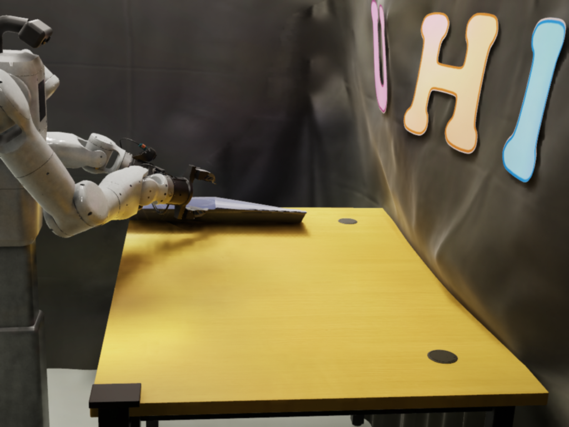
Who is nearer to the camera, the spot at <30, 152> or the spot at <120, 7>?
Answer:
The spot at <30, 152>
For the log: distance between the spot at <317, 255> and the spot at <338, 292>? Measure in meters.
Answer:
0.26 m
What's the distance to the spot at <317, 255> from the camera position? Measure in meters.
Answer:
2.10 m
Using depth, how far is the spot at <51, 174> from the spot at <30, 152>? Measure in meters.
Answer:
0.06 m
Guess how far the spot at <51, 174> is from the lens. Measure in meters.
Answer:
1.62 m
